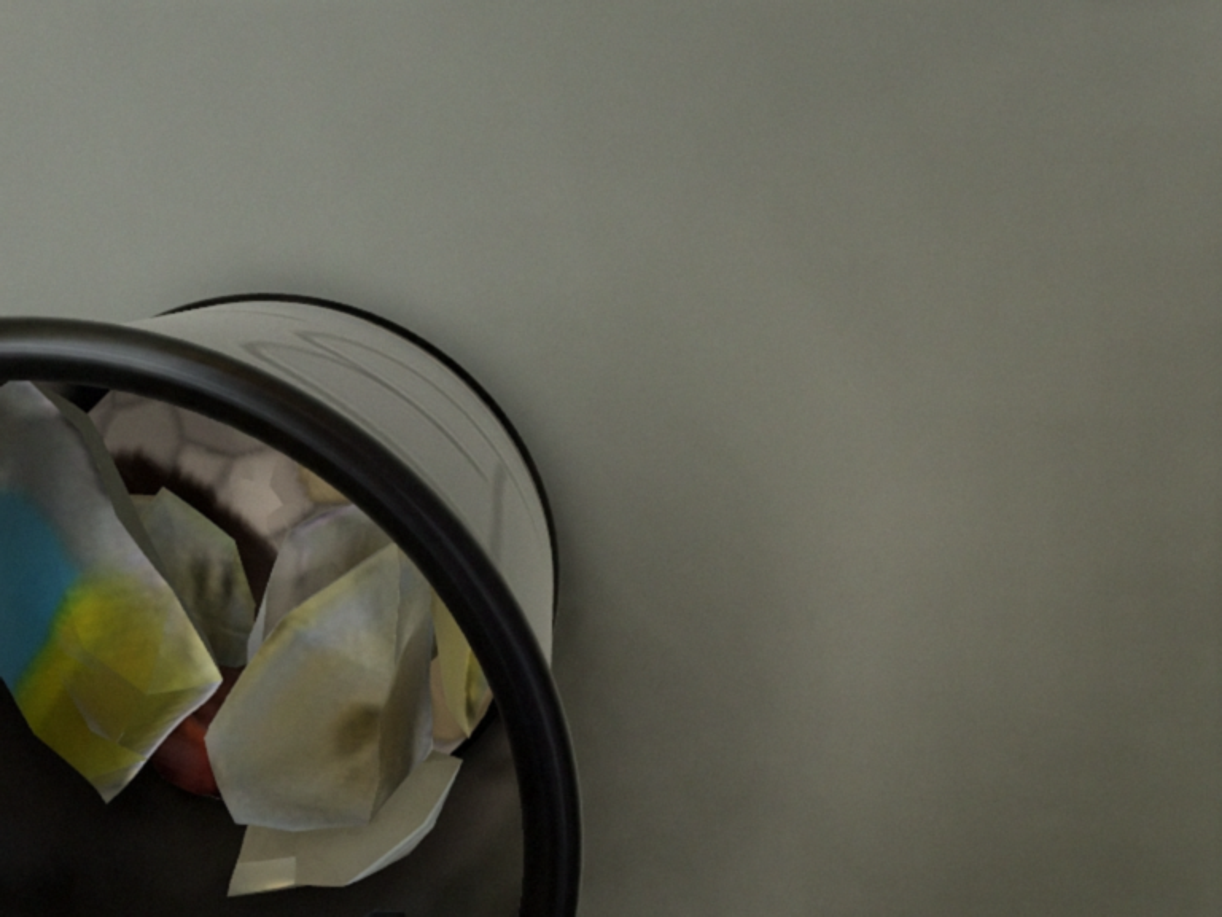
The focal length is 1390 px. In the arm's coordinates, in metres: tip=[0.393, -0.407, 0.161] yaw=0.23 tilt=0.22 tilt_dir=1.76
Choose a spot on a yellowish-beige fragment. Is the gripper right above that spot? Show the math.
Yellowish-beige fragment: at (338, 729)
Spot straight below the gripper: (580, 601)
Gap right in the picture ≈ -0.030 m
Gap up in the picture ≈ -0.003 m
Picture right, in the arm's axes = (cos(yaw), sin(yaw)) = (cos(0.23), sin(0.23)) = (0.974, 0.228)
Picture up, in the arm's axes = (-sin(yaw), cos(yaw)) = (-0.228, 0.974)
Move = gap right × picture right + gap up × picture up = -0.030 × (0.974, 0.228) + (-0.003) × (-0.228, 0.974) = (-0.029, -0.010) m
Target = tip + move = (0.393, -0.407) + (-0.029, -0.010) = (0.364, -0.417) m
Distance to move = √((-0.029)² + (-0.010)²) = 0.031 m
Lined up (within 0.02 m)? 0.031 ≥ 0.02, so no
